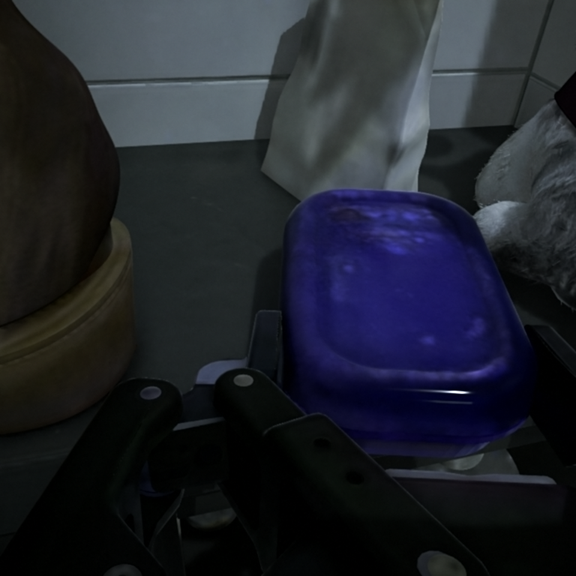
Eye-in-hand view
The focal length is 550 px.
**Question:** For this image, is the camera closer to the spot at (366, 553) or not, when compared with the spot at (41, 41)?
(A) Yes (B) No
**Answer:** A

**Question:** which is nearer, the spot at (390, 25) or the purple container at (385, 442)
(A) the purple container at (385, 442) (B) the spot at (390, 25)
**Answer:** A

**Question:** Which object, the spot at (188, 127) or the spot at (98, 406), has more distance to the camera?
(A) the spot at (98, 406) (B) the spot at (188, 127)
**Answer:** B

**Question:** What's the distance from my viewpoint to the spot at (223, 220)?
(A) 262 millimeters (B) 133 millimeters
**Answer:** A

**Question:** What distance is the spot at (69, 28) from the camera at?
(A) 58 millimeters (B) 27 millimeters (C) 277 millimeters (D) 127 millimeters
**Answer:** C

